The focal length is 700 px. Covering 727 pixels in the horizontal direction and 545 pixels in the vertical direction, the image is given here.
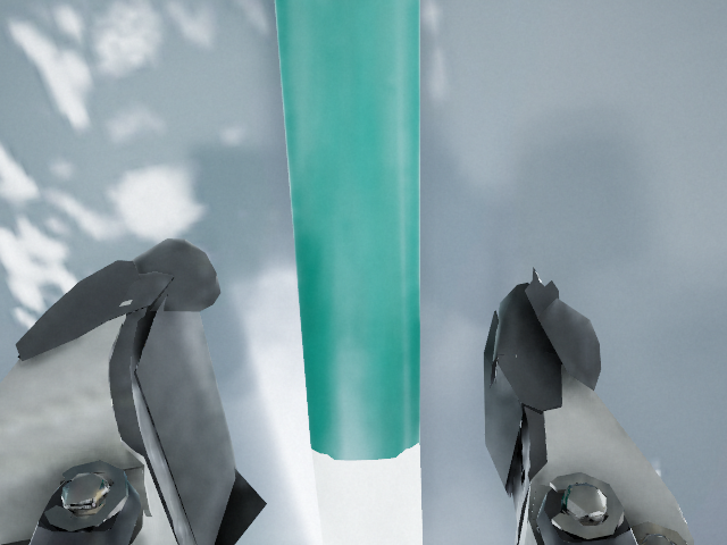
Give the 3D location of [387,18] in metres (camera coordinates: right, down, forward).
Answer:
(0.003, -0.036, 0.099)

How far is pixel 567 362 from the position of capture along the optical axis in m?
0.104

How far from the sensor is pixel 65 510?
76 mm

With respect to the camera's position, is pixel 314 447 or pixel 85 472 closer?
pixel 85 472

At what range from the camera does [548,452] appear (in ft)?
0.320

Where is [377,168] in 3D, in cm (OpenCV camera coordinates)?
(0.2, -1.6, 10.6)

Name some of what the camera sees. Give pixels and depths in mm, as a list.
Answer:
- squeegee (376, 300): 114 mm

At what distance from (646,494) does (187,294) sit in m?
0.067

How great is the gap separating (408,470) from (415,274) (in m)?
0.037

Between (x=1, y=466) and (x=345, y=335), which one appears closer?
(x=1, y=466)

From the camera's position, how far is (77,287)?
96 mm

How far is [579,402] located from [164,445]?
0.060 metres

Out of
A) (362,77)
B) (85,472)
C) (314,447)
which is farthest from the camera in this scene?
(314,447)

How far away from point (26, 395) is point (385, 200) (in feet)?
0.184

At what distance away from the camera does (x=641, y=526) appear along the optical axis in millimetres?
87

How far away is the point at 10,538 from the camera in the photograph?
0.089 metres

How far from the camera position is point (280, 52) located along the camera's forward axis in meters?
0.105

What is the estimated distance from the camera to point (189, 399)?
0.344 ft
